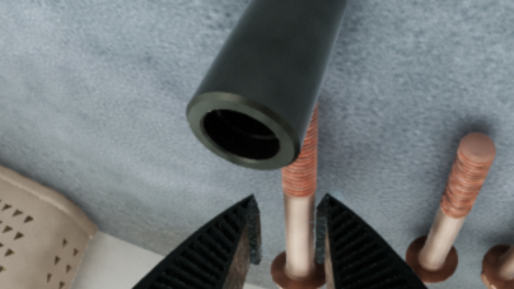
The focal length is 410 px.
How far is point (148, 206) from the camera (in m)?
0.21
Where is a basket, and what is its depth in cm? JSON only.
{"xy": [40, 242], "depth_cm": 22.7}
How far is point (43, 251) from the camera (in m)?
0.23
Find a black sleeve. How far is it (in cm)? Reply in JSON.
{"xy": [265, 88], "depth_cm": 5.4}
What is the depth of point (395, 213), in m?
0.14
